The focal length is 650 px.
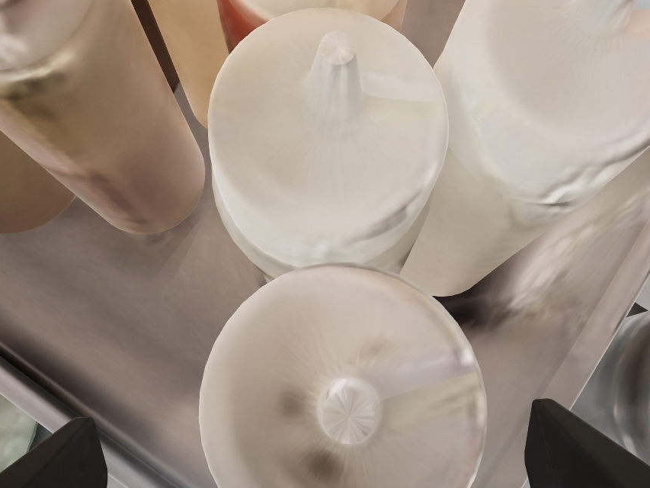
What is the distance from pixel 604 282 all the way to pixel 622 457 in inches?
2.77

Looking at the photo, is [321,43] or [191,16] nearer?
[321,43]

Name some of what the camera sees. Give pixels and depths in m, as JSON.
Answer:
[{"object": "short cream squeeze bottle", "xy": [353, 171], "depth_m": 0.114}]

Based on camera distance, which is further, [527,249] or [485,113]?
[527,249]

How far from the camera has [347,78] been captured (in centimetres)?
10.1

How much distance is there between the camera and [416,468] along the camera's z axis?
0.100 m

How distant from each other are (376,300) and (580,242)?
0.329 feet

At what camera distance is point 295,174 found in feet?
0.376

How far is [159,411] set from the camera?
0.193 meters

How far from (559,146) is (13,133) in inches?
5.37

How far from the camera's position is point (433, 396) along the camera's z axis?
102 mm

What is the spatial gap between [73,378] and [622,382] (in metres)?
0.154

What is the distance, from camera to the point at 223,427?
0.106 meters

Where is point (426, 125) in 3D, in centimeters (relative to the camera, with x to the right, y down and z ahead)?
(1.9, -2.2, 12.0)

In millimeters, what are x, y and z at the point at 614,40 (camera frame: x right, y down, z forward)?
(51, -36, 114)

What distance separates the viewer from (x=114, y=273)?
0.883ft

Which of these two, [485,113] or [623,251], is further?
[623,251]

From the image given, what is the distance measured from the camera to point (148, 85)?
0.187m
